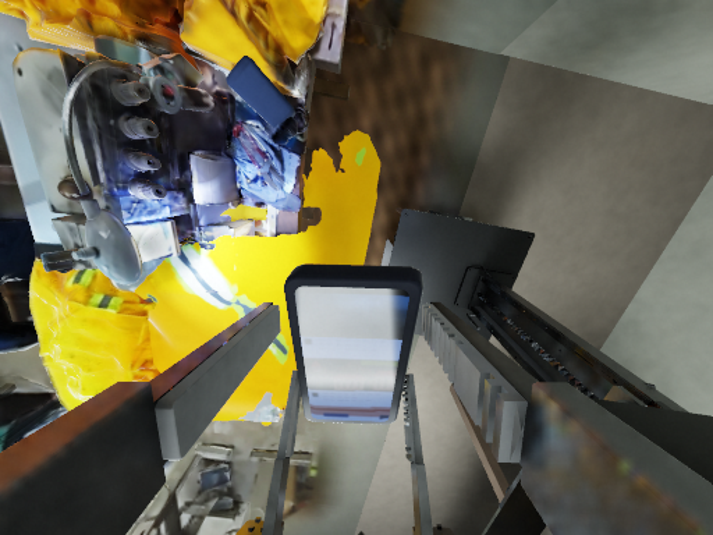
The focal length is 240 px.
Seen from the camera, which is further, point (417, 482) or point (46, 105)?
point (46, 105)

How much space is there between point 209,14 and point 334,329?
0.369 meters

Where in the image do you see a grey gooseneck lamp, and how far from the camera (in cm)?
(110, 247), 22.5 cm

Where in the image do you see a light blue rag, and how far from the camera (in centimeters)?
[255, 194], 45.1 centimeters

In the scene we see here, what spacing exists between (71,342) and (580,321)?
2.085 meters

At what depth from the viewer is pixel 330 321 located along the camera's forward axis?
0.147m

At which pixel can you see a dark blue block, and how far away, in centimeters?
(248, 71), 31.3 centimeters

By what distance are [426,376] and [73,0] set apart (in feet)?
5.881

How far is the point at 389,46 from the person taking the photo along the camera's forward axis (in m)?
0.951

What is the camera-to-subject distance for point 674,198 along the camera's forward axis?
3.741 ft

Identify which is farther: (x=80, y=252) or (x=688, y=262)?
(x=688, y=262)

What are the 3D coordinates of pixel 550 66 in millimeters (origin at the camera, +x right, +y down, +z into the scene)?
(795, -824, 970)

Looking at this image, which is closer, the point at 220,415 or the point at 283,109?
the point at 283,109

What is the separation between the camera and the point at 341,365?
16.9 cm

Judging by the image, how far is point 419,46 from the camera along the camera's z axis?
3.119 ft

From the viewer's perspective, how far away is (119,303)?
49.3 centimetres

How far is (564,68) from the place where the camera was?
970mm

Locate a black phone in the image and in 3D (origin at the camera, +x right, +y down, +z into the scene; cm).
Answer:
(332, 326), at (-1.5, 3.7, 15.0)

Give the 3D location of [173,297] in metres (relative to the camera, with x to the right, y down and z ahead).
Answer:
(-0.334, 0.055, 0.432)

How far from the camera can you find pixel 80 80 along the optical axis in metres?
0.216

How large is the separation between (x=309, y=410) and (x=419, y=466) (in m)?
0.092
